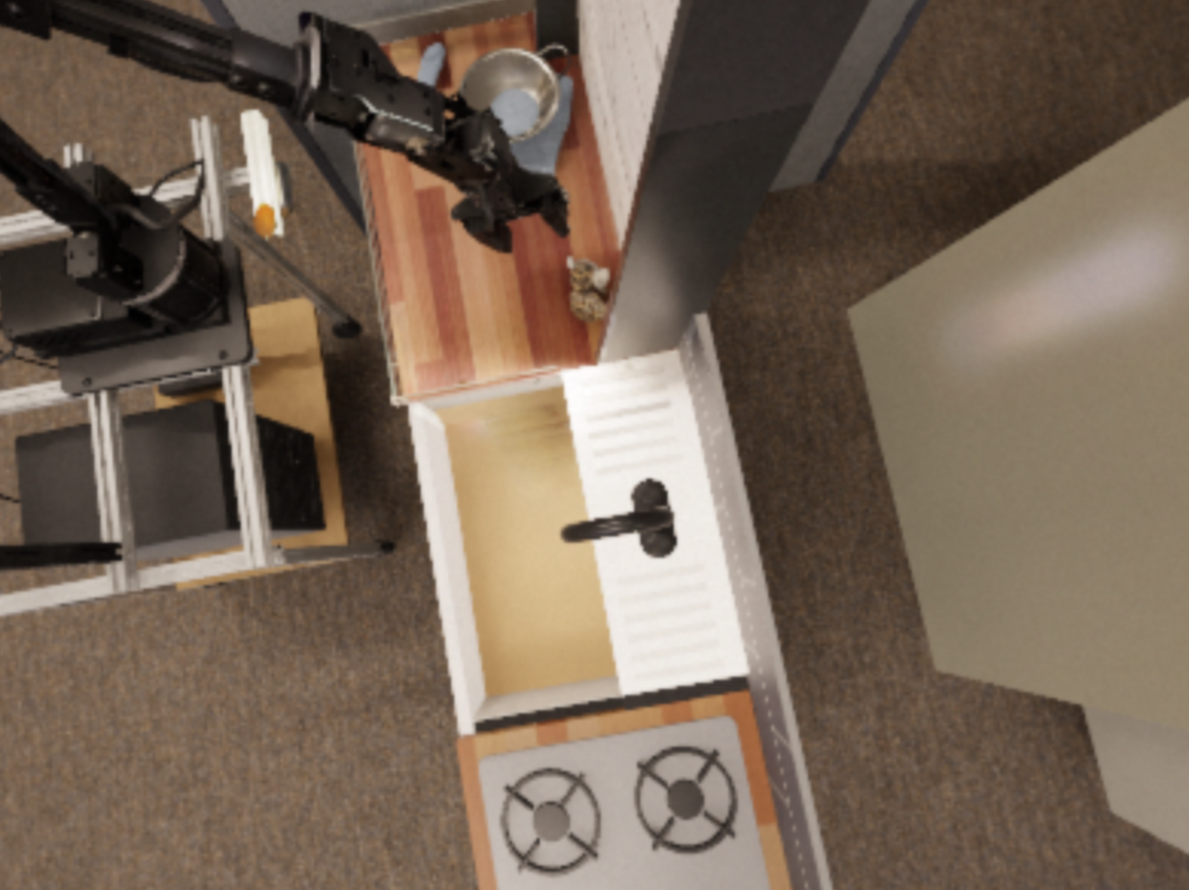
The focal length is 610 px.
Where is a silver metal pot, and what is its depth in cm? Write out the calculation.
Pixel: (489, 80)
Edge pixels: (487, 52), (554, 110)
Apparent span = √((554 − 487)² + (110 − 52)²) = 89 px
Actual span ≈ 8.5 cm
Depth = focal length × actual span / apparent span = 610 × 8.5 / 89 = 58.3 cm
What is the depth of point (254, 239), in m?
0.789
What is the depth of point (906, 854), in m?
1.025
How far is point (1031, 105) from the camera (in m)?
1.144
